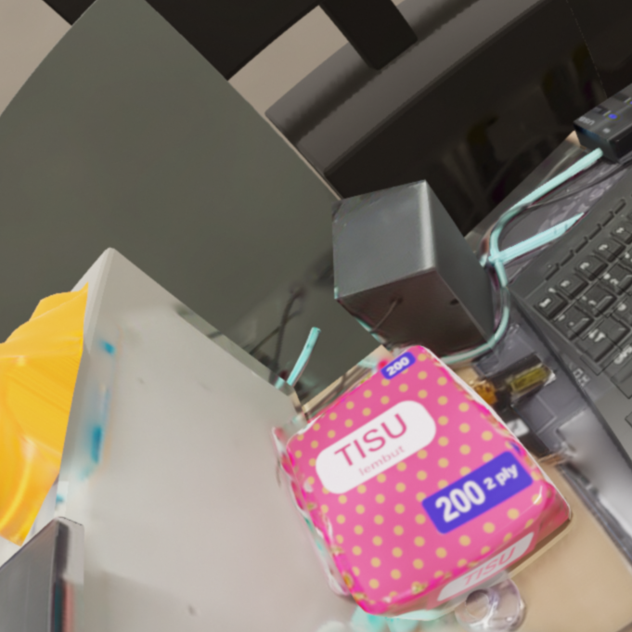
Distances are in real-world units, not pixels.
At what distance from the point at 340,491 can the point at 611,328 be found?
0.157m

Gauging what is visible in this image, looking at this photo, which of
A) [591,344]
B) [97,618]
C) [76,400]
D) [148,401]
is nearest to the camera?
[97,618]

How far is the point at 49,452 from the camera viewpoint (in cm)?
11.3

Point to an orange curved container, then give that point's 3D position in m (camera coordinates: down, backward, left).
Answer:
(10, 383), at (0.021, -0.117, 0.093)

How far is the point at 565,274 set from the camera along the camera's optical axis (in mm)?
235

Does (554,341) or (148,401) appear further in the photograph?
(554,341)

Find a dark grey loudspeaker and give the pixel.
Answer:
[380, 283]

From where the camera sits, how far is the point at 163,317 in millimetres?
244

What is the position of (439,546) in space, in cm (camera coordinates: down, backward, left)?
(8.8, -15.6, -4.7)

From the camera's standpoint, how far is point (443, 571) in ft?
0.488

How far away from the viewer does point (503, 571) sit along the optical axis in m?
0.164

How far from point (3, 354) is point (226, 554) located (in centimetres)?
10.7

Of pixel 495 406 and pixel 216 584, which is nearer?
pixel 216 584

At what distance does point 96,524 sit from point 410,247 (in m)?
0.181

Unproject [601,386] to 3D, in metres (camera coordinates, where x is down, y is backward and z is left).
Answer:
(0.034, -0.189, -0.137)

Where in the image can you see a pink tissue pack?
[407,483]

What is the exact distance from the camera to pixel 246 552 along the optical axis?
0.510 feet

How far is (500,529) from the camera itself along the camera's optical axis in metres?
0.145

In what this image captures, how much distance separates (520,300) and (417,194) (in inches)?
3.36

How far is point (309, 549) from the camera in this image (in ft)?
0.626
